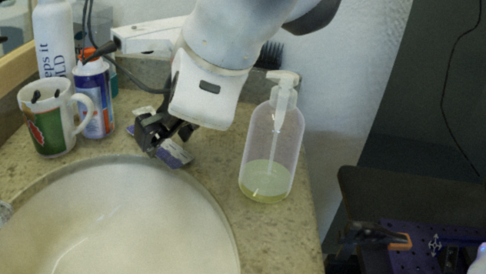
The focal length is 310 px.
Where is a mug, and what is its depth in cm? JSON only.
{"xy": [42, 119], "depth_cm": 36.6}
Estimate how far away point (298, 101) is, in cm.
67.5
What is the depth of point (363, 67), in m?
0.626
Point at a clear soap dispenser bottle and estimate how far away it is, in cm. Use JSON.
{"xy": [265, 168], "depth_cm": 38.8}
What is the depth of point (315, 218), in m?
0.415
